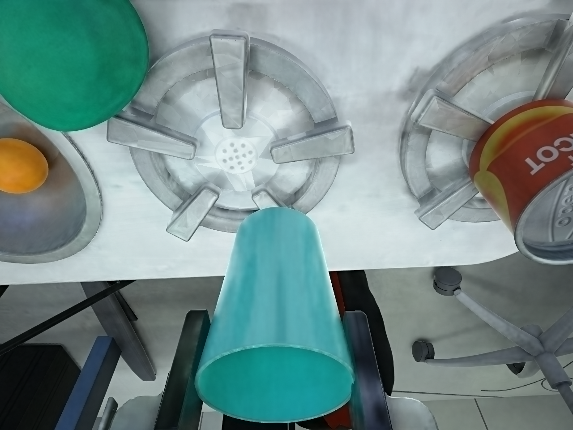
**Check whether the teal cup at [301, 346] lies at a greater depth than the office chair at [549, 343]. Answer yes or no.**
No.

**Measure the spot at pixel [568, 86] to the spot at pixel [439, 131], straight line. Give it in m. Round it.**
Approx. 0.06 m.

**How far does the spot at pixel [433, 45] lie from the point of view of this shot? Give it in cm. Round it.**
Approx. 18 cm.

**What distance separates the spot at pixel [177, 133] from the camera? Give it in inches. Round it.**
Approx. 8 in.

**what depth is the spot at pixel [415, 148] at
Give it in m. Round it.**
Approx. 0.21 m.

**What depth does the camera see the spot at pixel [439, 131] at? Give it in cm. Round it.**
Approx. 19 cm.

